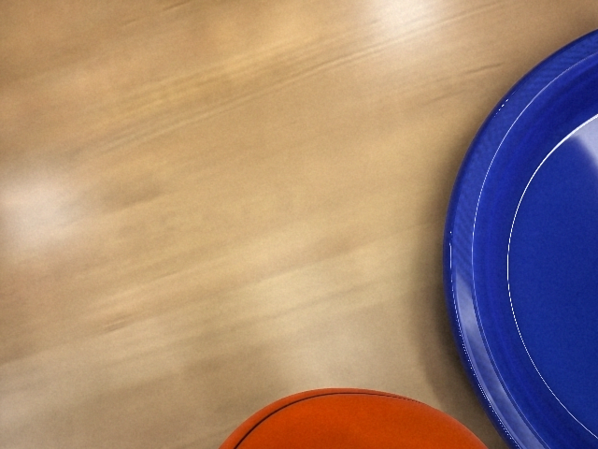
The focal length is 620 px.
Can you tell me which is farther away, the point at (309, 45) or the point at (490, 313)? Return JSON.
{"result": "point at (309, 45)"}
depth of the point at (195, 65)
Give it in centimetres. Return JSON.
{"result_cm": 29.9}
How far does the point at (582, 311) lie from the point of view of this shot (centimetres)? Return JSON.
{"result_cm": 25.6}
depth of the point at (416, 137)
Give it in centimetres. Return JSON.
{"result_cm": 28.1}
How far is it from the point at (384, 220) over to the point at (245, 73) (centimetres)? Return JSON.
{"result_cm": 9.7}
Tell me how far into the scene the point at (384, 220) sits, measured from the camera. Give it in centimetres. Return JSON.
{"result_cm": 27.4}
What's the distance from my viewpoint to the point at (245, 73) (centimetres)? Return JSON.
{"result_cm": 29.6}
